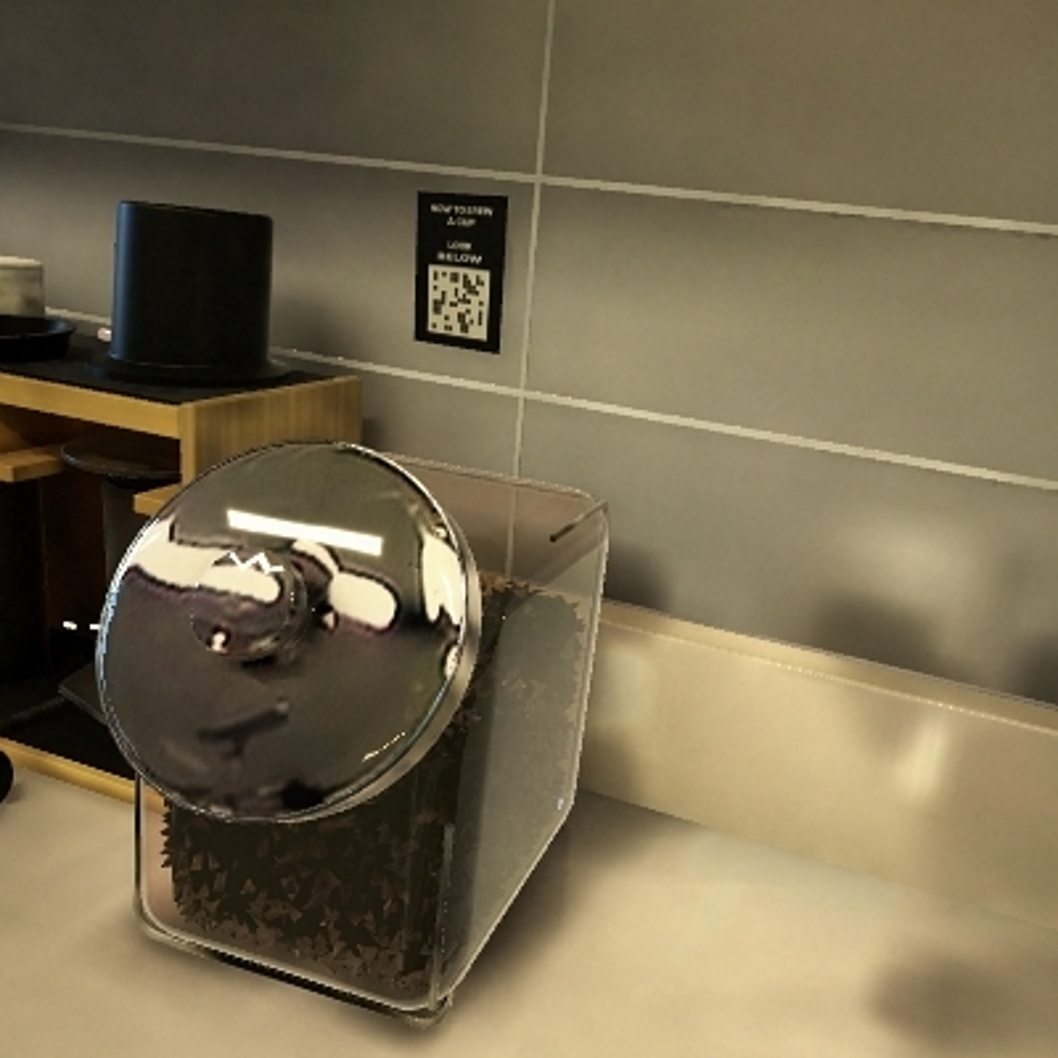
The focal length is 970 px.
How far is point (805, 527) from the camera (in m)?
0.461
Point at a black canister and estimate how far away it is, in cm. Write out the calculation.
Location: (215, 334)
Opposite edges: (185, 388), (203, 209)
Apparent size = sqrt((203 - 185)^2 + (388 - 209)^2) = 180 px
Actual size: about 7.8 cm
Depth = focal length * actual size / apparent size = 970 * 7.8 / 180 = 42.0 cm
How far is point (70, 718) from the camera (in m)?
0.505
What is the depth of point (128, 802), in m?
0.455
